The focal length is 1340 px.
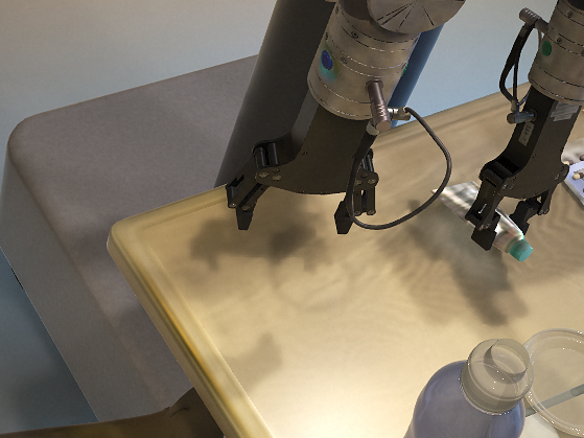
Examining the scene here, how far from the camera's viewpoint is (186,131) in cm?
176.7

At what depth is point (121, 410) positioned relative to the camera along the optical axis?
5.310 ft

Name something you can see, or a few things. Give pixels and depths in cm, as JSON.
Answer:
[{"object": "drinking straw", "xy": [578, 391], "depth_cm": 96.3}]

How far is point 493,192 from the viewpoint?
3.600 ft

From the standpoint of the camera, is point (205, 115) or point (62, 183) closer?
point (62, 183)

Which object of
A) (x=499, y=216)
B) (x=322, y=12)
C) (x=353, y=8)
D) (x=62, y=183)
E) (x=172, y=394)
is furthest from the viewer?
(x=62, y=183)

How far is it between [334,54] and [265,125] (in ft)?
2.007

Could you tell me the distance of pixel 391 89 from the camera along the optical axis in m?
0.864

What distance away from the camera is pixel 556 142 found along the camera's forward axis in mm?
1102

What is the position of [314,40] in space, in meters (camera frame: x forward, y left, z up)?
(1.332, -0.023, 0.177)

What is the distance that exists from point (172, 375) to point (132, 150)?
0.333m

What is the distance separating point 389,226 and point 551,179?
28.3 cm

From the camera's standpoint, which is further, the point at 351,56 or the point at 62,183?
the point at 62,183

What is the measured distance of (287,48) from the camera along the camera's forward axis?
4.489 ft

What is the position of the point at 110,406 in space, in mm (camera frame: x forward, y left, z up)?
(1647, 222, -228)

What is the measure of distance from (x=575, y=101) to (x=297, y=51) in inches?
14.92

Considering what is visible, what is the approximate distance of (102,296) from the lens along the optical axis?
1.584m

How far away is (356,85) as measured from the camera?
84.8 centimetres
